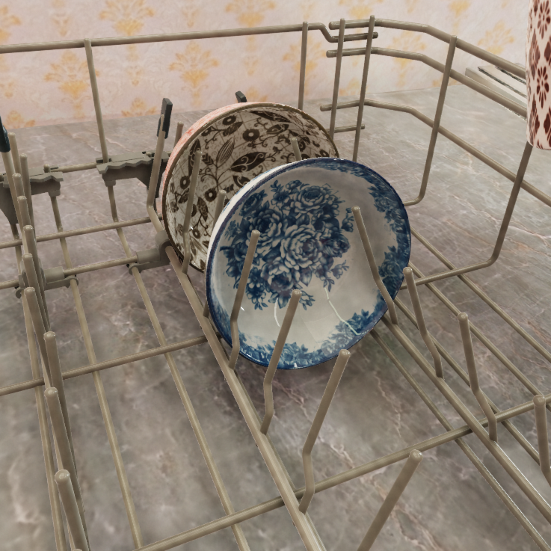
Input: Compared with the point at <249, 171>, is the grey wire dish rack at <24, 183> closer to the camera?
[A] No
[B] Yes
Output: B
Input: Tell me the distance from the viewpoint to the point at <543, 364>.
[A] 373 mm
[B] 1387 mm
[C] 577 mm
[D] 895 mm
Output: A
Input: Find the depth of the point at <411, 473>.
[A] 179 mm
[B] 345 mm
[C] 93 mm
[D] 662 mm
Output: A
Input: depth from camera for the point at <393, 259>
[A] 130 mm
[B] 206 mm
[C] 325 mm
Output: C
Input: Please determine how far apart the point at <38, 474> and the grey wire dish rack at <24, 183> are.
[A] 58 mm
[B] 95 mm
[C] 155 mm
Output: C
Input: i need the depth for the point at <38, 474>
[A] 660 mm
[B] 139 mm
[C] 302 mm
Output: C
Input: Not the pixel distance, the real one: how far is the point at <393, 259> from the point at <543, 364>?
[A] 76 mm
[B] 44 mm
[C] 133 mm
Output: C
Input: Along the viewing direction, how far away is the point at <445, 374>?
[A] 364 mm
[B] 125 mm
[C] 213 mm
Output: A
